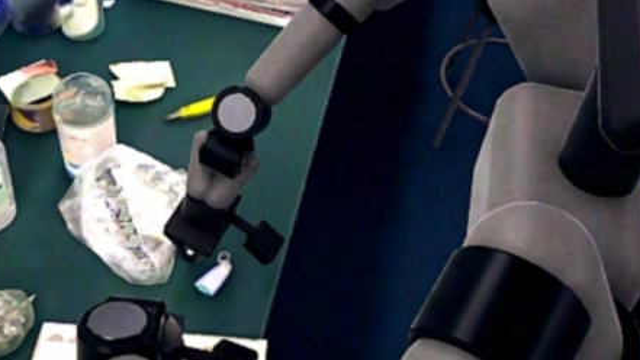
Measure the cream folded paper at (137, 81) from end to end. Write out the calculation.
Real span ≈ 10.3 cm
Edge pixels: (112, 82), (174, 80)
Apparent span = √((174 - 112)² + (82 - 80)²) = 62 px
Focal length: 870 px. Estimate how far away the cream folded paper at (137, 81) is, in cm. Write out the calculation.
Distance = focal length · real span / apparent span = 870 · 10.3 / 62 = 144.5 cm
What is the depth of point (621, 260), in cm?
59.4
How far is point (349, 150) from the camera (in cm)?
237.6
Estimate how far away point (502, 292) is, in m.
0.473
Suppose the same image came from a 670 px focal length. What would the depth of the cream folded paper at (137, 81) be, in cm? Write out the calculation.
Distance = focal length · real span / apparent span = 670 · 10.3 / 62 = 111.3 cm
